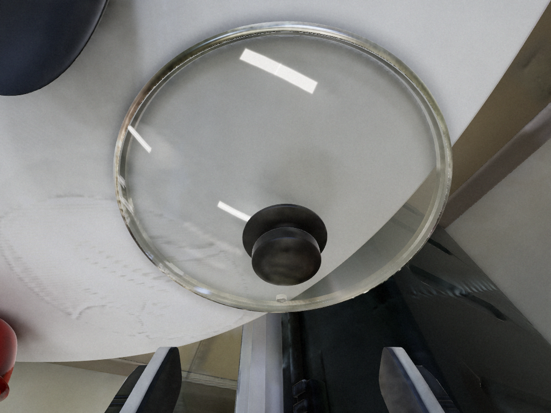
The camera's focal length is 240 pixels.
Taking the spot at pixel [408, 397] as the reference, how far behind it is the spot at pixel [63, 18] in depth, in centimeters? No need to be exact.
~4 centimeters
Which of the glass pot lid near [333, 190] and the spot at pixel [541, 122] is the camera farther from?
the spot at pixel [541, 122]
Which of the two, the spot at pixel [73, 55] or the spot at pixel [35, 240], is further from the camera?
the spot at pixel [35, 240]
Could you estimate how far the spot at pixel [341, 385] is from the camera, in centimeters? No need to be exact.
~40 centimeters
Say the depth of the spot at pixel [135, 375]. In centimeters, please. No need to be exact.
~8 centimeters
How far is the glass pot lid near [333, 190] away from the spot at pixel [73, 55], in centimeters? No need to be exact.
~14 centimeters
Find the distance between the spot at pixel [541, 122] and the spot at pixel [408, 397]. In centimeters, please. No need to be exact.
~124 centimeters
